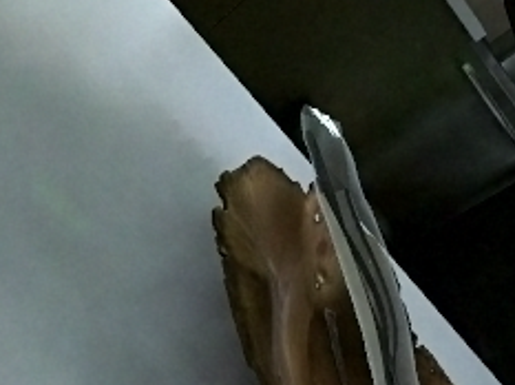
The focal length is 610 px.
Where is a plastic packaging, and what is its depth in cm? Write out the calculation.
Position in the image: (330, 173)
Opposite edges: (342, 270), (388, 257)
Size in pixels = √((388 − 342)² + (270 − 257)²) = 48 px
True size ≈ 2.6 cm
Distance from the camera = focal length × true size / size in pixels = 610 × 2.6 / 48 = 33.0 cm
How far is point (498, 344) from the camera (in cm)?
211.7
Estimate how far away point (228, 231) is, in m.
0.327
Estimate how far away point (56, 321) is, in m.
0.275
